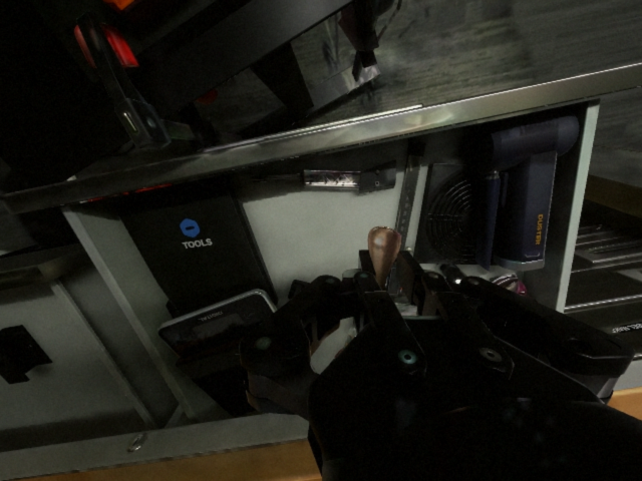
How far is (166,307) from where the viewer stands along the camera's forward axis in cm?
33.6

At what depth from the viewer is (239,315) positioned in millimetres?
307

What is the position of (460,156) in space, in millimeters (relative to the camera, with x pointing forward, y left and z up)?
(260, -165, 98)

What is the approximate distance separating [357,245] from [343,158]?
10.9 centimetres

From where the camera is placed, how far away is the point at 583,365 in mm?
69

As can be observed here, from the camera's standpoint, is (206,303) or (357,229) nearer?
(357,229)

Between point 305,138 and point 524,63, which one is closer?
point 305,138

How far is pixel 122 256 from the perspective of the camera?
0.291m

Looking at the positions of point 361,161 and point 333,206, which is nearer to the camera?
point 361,161

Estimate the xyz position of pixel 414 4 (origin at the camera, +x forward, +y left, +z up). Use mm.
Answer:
(816, -344, 848)

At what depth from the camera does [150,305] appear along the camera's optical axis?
1.031 ft

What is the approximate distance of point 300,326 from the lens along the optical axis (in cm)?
8.7

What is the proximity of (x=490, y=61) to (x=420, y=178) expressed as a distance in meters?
1.003

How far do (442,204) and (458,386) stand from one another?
0.250m

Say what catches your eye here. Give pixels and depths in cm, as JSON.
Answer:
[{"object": "black tool box", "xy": [186, 233], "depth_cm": 28.1}, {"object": "open drawer", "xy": [341, 225], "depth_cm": 29.8}]

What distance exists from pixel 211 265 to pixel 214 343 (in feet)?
0.364

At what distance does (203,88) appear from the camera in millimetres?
235

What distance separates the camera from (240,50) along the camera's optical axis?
0.221m
